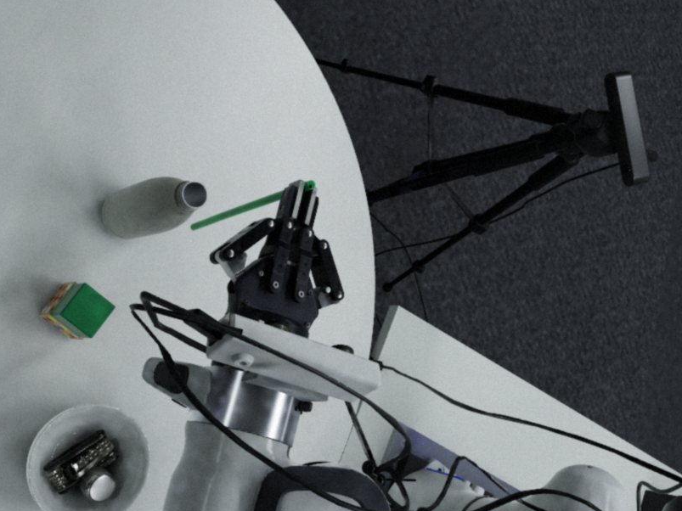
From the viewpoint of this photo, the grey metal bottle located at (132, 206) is 1.07m away.
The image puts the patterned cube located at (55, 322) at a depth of 1.11m.
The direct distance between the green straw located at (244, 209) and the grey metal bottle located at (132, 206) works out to 0.26m.
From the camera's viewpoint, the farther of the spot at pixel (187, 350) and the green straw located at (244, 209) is the spot at pixel (187, 350).
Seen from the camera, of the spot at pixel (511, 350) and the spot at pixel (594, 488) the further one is the spot at pixel (511, 350).
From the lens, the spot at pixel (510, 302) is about 2.61m away.
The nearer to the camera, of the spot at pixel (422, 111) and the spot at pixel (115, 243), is the spot at pixel (115, 243).
